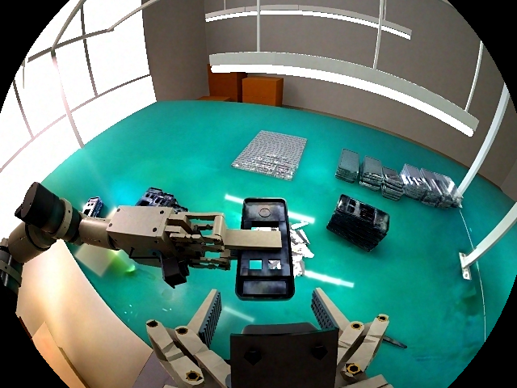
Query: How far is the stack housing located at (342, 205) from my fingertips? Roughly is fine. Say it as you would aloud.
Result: Twenty-nine centimetres
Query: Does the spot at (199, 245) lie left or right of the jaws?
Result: Left
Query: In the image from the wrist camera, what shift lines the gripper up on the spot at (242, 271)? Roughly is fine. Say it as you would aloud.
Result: Left two centimetres, then up one centimetre
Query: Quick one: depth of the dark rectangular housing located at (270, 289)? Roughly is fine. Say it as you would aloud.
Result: Sixteen centimetres
